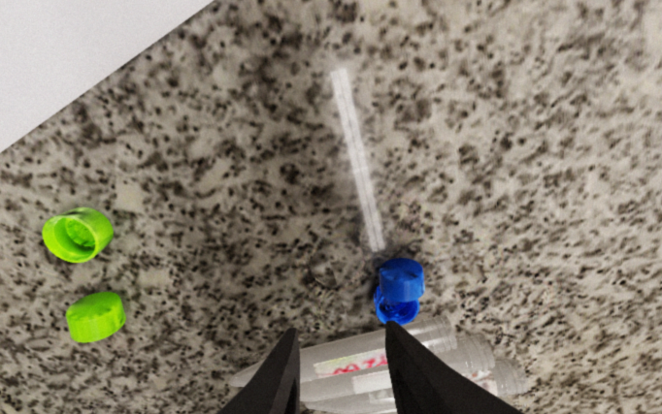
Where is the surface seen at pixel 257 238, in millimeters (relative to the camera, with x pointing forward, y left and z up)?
(142, 35, -15)

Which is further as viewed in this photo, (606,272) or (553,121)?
(606,272)

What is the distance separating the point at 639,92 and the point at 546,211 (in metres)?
0.059

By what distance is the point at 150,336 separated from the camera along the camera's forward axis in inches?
6.25

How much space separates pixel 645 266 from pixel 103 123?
0.864 feet

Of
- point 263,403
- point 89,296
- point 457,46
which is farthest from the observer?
point 89,296

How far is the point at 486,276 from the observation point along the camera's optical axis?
155 millimetres

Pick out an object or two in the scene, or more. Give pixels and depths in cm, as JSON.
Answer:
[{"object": "open green cap", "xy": [79, 232], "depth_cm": 13.6}, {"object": "blue cap", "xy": [397, 288], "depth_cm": 13.1}]

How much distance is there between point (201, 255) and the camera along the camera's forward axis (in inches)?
5.67

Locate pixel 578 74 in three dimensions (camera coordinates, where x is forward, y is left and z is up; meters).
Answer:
(0.124, -0.100, 0.054)

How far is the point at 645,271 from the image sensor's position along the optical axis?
158mm

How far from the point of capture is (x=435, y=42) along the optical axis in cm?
11.8

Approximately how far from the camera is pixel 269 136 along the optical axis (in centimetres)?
12.7

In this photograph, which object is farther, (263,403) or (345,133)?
(345,133)

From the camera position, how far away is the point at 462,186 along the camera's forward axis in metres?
0.138

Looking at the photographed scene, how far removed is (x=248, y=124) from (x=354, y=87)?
46 millimetres

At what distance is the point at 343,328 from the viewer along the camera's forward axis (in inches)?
6.37

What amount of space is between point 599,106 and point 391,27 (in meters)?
0.094
